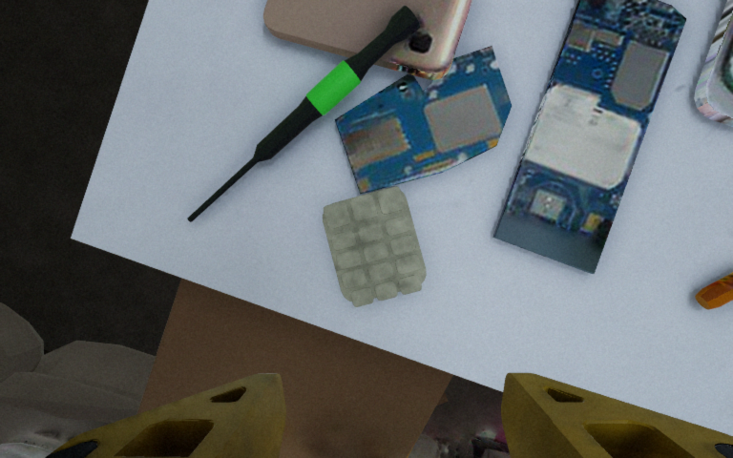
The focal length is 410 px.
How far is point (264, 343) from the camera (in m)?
0.24
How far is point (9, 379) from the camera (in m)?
0.63
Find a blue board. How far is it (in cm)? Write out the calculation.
Location: (453, 111)
Opposite edges: (345, 150), (508, 94)
Size in the image = √((508 - 345)² + (150 - 94)²) = 172 px
Physical size ≈ 7.7 cm
Distance from the camera = focal length × physical size / size in the image = 410 × 7.7 / 172 = 18.4 cm
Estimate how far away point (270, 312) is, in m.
0.24
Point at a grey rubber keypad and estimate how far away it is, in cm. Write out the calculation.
Location: (390, 247)
Opposite edges: (361, 195), (388, 299)
Size in the image = √((388 - 361)² + (299 - 195)²) = 107 px
Physical size ≈ 4.8 cm
Distance from the camera = focal length × physical size / size in the image = 410 × 4.8 / 107 = 18.4 cm
